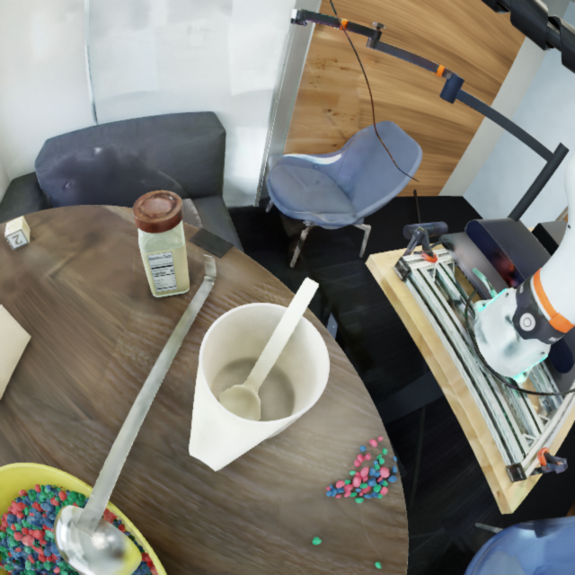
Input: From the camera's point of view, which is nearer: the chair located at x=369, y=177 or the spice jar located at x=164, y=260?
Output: spice jar
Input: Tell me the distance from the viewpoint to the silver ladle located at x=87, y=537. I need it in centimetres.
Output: 9.7
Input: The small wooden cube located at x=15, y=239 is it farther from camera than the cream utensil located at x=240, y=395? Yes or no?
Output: Yes.
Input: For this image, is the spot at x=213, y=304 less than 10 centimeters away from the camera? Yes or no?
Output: No.
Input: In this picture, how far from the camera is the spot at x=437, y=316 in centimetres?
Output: 50.9
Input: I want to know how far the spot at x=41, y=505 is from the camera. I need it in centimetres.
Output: 11.9
